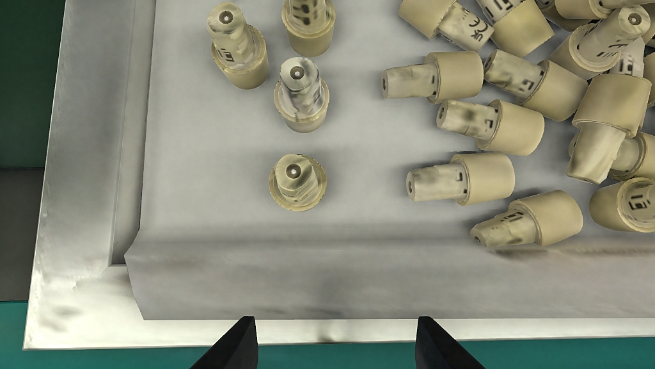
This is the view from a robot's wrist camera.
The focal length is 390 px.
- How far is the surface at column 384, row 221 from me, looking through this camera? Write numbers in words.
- One hundred sixty-seven millimetres.
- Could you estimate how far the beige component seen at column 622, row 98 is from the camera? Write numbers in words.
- One hundred forty-one millimetres.
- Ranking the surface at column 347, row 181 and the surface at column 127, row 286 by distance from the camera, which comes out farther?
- The surface at column 347, row 181.
